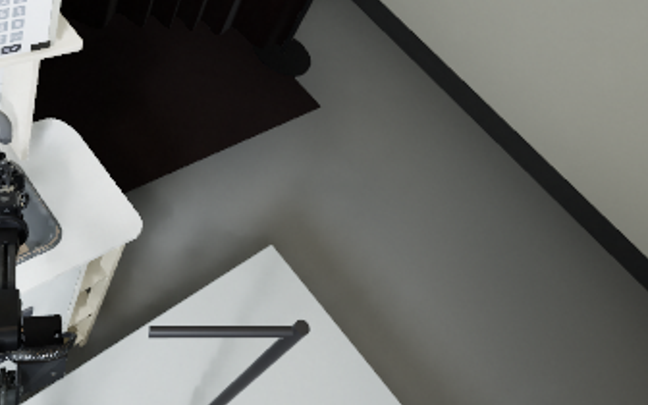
The depth of pixel x=440, y=280 is 6.3ft.
Measured from the camera, pixel x=149, y=193 is 5.2ft away.
Relative to the camera, pixel x=62, y=4 sits at a depth of 5.7ft.
The distance between the lens and pixel x=355, y=294 is 5.7ft.
Pixel x=139, y=110 appears at a camera distance of 5.6ft.
distance from pixel x=6, y=58 to pixel x=373, y=168 is roughly 5.2ft
